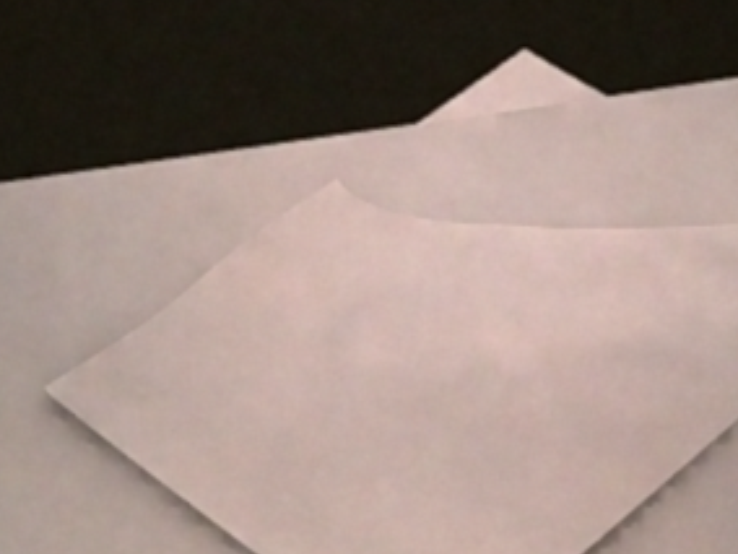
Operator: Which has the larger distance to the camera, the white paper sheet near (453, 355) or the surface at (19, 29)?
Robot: The surface at (19, 29) sits farther back.
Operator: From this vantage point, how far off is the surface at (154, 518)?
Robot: Looks like 401 mm.
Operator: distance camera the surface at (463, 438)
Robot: Close to 411 mm.
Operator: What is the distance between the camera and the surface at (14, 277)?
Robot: 449 mm or so.
